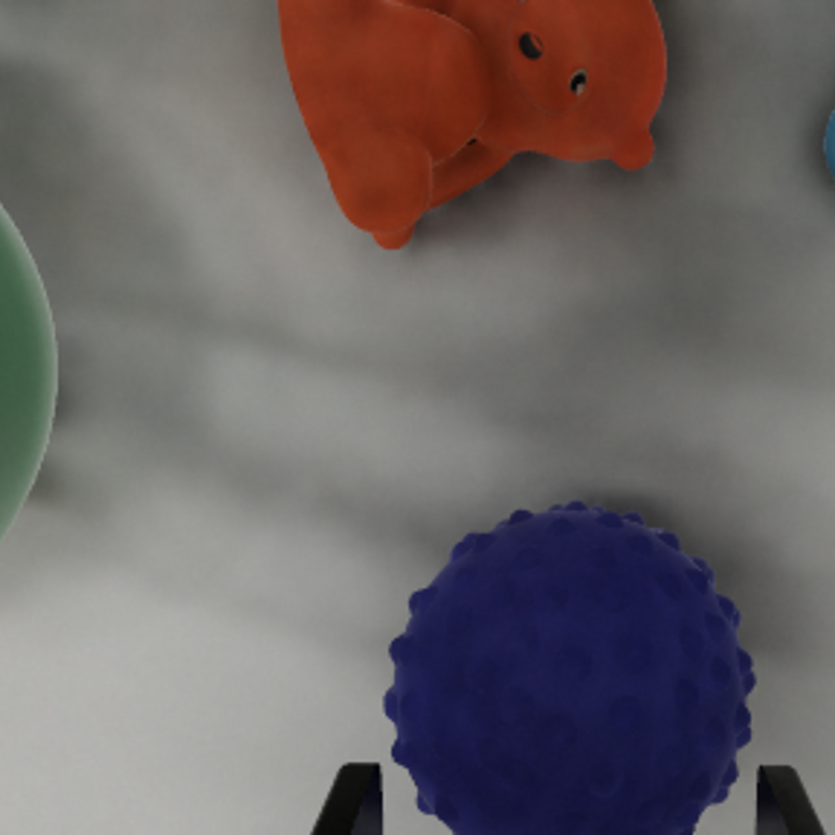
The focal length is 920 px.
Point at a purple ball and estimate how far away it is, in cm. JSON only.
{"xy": [569, 720], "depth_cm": 17.8}
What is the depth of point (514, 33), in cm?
19.4
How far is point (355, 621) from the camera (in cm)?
26.1
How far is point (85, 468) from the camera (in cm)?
25.0
